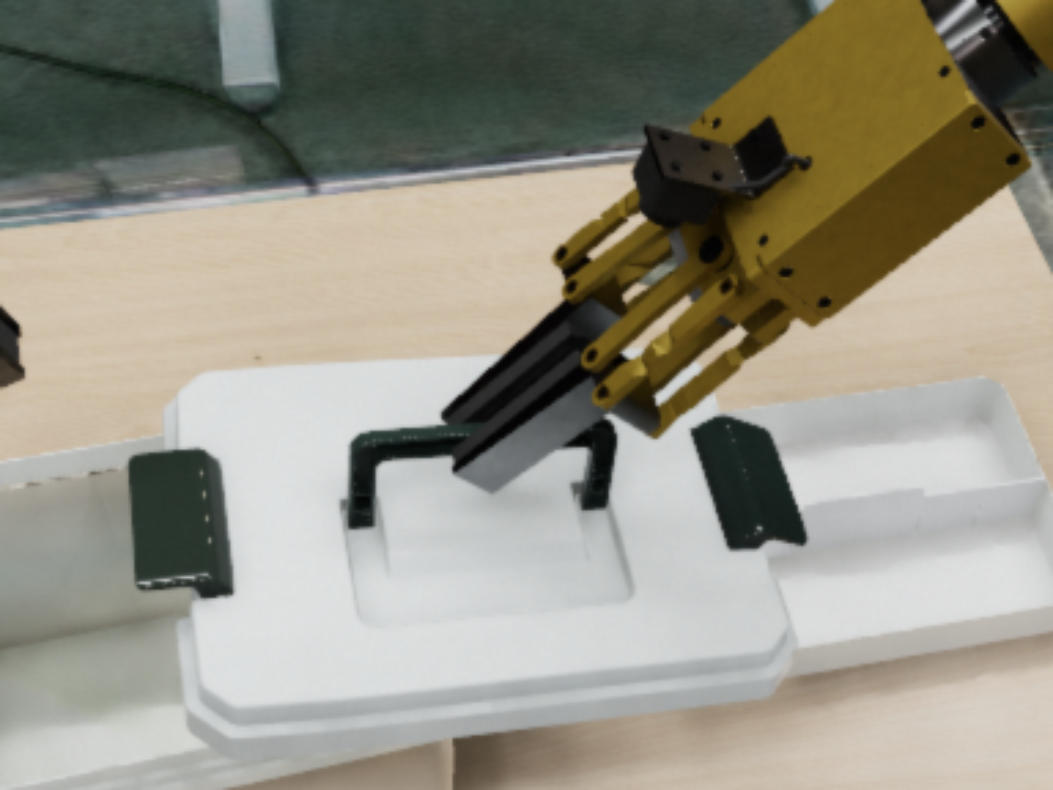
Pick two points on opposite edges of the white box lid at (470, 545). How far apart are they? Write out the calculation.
Real size ≈ 26.4 cm
Edge pixels: (134, 573), (803, 519)
Size in the image = √((803 - 134)² + (573 - 519)²) = 671 px
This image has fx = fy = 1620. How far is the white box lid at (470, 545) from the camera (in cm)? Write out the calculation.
Distance from the camera = focal length · real size / size in the image = 1620 · 26.4 / 671 = 63.7 cm
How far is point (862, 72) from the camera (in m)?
0.538
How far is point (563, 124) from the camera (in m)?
2.014
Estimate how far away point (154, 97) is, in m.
1.965
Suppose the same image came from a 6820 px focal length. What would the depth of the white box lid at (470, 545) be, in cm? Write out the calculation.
Distance from the camera = focal length · real size / size in the image = 6820 · 26.4 / 671 = 268.3 cm
